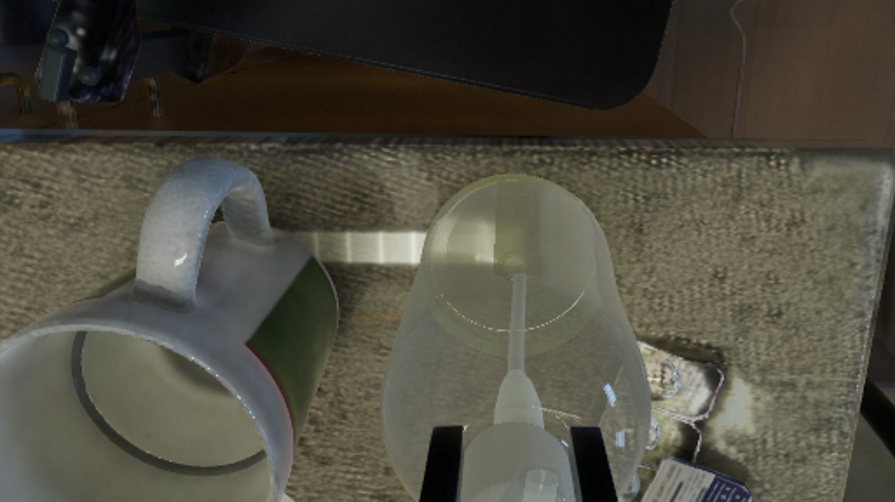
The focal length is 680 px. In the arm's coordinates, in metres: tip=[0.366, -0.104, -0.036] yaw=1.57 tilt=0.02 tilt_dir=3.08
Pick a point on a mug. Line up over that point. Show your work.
Mug: pixel (168, 424)
Spot straight below the gripper: (514, 377)
Error right in the image ~ -0.130 m
Error up in the image ~ -0.053 m
Image right, in the arm's axes = (cos(yaw), sin(yaw)) = (cos(1.57), sin(1.57)) = (0.001, 1.000)
Image up, in the arm's axes = (-sin(yaw), cos(yaw)) = (-1.000, 0.001)
Move = error right * image right + error up * image up = -0.130 * (0.001, 1.000) + (-0.053) * (-1.000, 0.001) = (0.053, -0.130) m
Goal = tip + move = (0.366, -0.104) + (0.053, -0.130) = (0.419, -0.234) m
Length of the move = sqrt(0.053**2 + (-0.130)**2) = 0.140 m
Lined up before moving (within 0.02 m)? 0.140 >= 0.02, so no
